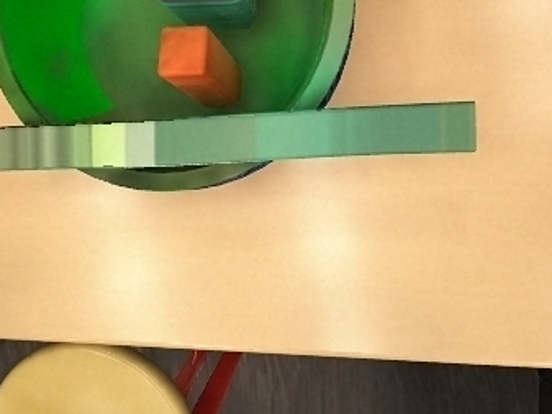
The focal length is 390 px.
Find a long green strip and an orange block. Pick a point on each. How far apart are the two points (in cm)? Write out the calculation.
Long green strip: at (27, 141), depth ≈ 14.4 cm
Orange block: at (202, 79), depth ≈ 14.0 cm
Gap across the image ≈ 7.0 cm
Depth gap = 14.4 − 14.0 = 0.4 cm
Straight-line distance = √(gap across the image² + depth gap²) = √(7.0² + 0.4²) = 7.0 cm
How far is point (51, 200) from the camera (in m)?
0.219
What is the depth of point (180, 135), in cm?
13.6
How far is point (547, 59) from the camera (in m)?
0.185
